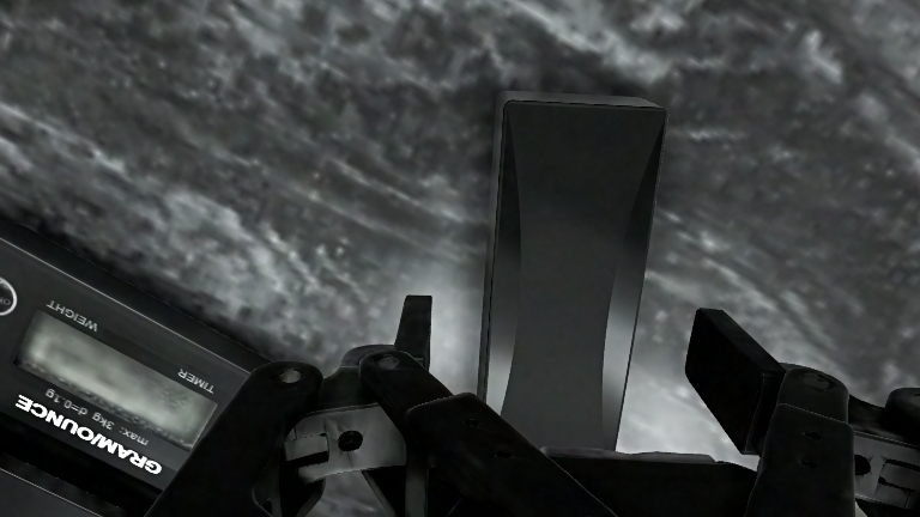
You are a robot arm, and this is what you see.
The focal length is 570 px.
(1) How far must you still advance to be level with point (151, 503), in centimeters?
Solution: Roughly 1.3 centimeters ahead of the tips.
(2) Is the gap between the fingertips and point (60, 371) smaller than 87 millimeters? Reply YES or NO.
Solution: NO
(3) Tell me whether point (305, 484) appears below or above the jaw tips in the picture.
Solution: In the picture, point (305, 484) is below the jaw tips.
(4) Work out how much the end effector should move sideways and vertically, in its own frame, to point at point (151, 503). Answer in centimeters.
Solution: The gripper should go 14.3 centimeters left and 8.2 centimeters down.
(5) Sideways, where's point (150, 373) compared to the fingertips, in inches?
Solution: Just about 5.2 inches left.
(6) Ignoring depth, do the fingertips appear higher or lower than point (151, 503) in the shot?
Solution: In the shot, the fingertips appear higher than point (151, 503).
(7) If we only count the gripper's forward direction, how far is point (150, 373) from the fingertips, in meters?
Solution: 0.012 meters ahead.
